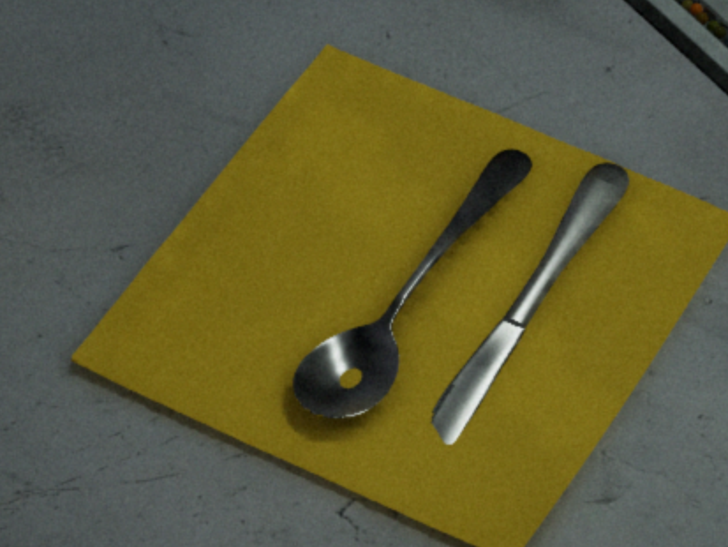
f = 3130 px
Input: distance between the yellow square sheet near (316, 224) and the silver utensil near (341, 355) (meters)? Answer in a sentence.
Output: That's roughly 0.07 metres.
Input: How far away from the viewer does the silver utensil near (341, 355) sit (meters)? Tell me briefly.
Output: Maybe 1.23 metres.
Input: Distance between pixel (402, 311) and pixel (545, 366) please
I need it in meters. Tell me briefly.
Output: Around 0.06 metres, point to point.
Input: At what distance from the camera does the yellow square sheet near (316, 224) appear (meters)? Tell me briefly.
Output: Maybe 1.28 metres.
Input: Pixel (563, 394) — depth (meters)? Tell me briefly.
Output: Close to 1.22 metres.
